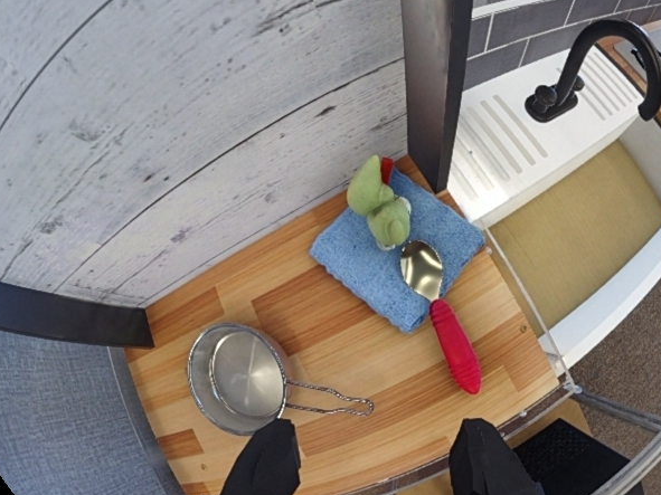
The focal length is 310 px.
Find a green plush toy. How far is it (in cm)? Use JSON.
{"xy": [367, 192], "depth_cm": 20.7}
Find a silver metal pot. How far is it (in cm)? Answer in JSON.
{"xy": [230, 391], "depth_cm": 23.0}
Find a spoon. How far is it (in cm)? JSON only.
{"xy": [428, 263], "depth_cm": 23.4}
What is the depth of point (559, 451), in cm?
34.5
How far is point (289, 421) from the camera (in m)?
0.085
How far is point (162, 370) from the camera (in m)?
0.243
